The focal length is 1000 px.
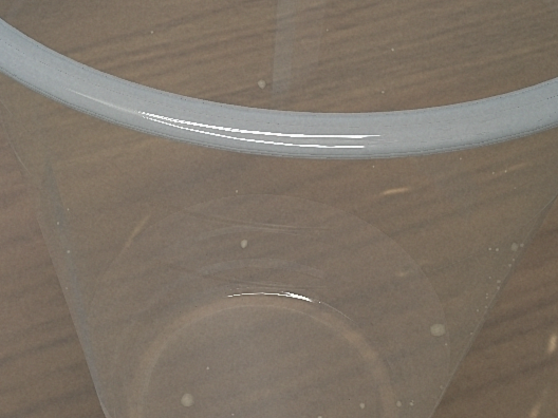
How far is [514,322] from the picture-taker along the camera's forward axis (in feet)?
0.74

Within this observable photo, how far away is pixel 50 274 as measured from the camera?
22.6 cm

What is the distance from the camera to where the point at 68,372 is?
0.21 meters

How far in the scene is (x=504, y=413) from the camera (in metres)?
0.21
